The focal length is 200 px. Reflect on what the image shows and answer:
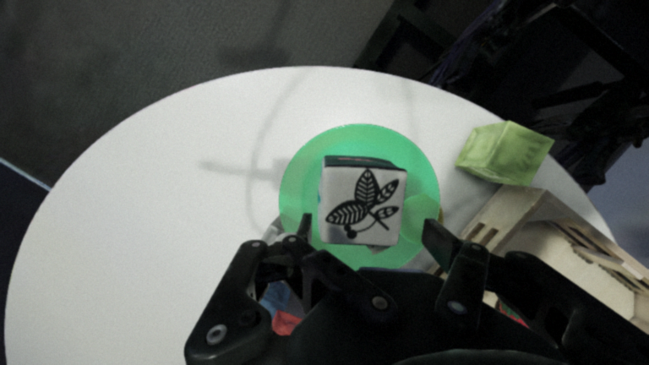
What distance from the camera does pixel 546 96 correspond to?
368 millimetres

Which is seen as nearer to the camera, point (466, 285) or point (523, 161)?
point (466, 285)

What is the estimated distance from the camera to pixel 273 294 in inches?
9.83

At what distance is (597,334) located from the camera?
0.061 meters

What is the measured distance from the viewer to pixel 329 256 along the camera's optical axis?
0.292ft

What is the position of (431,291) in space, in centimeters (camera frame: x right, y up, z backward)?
(4.3, -4.4, -7.9)

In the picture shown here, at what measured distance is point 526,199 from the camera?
0.226 metres

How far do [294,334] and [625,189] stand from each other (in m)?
1.566

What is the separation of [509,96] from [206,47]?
4.781 feet

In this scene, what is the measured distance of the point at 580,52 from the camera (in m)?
0.915

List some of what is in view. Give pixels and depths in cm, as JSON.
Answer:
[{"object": "light green block", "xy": [484, 145], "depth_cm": 22.6}]

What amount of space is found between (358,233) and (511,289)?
0.110 meters

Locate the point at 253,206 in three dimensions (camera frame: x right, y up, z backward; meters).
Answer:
(-0.099, -0.034, -0.278)

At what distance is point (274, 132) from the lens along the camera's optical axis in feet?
0.865

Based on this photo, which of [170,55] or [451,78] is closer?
[451,78]

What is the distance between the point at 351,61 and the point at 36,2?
4.884ft

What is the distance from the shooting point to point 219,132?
265 mm

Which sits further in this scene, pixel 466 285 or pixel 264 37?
pixel 264 37
